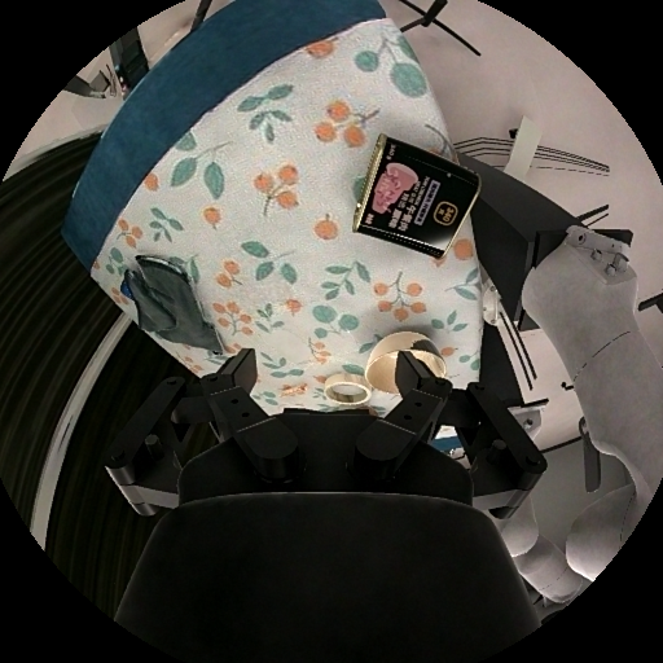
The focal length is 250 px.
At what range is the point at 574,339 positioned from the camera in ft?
0.580

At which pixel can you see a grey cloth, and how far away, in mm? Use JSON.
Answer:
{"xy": [170, 314], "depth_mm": 360}

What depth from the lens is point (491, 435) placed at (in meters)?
0.071

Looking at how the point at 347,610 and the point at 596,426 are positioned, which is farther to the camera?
the point at 596,426

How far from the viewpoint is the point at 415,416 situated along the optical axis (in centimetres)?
7.2

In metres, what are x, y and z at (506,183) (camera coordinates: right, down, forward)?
(0.356, -0.301, 0.354)

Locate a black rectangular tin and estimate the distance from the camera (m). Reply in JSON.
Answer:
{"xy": [403, 210], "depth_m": 0.176}

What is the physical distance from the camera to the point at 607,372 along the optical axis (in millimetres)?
126

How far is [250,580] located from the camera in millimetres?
14

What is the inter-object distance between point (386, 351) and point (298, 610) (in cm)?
30.9

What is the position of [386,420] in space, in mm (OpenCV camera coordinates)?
(17, 27, 71)

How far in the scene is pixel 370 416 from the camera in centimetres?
8.2

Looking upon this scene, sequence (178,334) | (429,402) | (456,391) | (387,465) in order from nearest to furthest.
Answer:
1. (387,465)
2. (429,402)
3. (456,391)
4. (178,334)

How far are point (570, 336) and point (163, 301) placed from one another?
0.563 m

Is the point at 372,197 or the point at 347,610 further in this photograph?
the point at 372,197

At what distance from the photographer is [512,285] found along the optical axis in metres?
0.301

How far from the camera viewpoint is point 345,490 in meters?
0.052

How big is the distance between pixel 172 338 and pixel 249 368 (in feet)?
1.231

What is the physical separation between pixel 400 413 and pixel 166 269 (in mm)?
361
